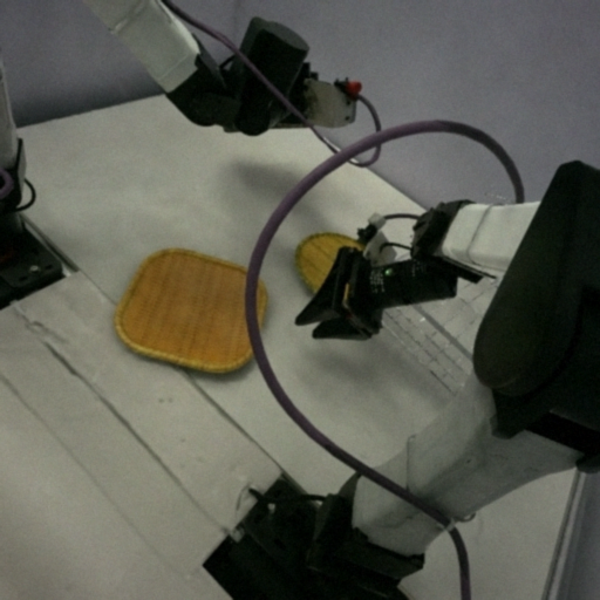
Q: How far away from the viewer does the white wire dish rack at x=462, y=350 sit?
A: 586 mm
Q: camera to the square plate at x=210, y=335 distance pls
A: 606 mm
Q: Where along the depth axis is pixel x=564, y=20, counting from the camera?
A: 693 mm
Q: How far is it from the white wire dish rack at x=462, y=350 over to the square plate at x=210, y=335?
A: 363 mm
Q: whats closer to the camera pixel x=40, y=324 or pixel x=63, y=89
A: Pixel x=40, y=324
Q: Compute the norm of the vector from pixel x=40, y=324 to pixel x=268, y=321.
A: 314 mm
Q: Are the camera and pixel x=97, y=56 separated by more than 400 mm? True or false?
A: True
